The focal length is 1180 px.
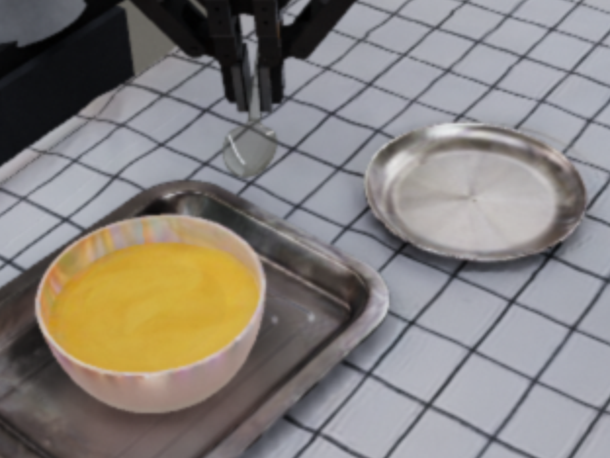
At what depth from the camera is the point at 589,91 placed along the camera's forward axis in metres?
0.838

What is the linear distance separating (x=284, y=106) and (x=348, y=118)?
0.048m

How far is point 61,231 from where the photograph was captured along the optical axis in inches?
28.76

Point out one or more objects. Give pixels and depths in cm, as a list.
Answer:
- clear grey spoon (249,143): 67.9 cm
- silver metal plate (466,183): 75.7 cm

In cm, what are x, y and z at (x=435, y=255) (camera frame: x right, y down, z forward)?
(7.8, 1.6, 70.8)

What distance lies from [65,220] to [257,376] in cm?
18.3

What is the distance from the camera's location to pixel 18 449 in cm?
60.1

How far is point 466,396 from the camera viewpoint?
0.621 metres

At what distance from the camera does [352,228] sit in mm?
727

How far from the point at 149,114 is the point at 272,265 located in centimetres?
18.4

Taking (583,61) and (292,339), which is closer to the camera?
(292,339)

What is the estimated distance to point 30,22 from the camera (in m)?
0.873

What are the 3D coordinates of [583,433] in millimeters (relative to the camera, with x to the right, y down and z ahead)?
(141, 103, 600)

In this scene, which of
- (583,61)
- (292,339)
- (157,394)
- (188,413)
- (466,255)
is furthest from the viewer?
(583,61)

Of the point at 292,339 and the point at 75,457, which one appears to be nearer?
the point at 75,457

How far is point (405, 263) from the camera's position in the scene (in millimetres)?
703

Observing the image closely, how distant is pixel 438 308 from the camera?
67.3 cm

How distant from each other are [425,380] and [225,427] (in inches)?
4.28
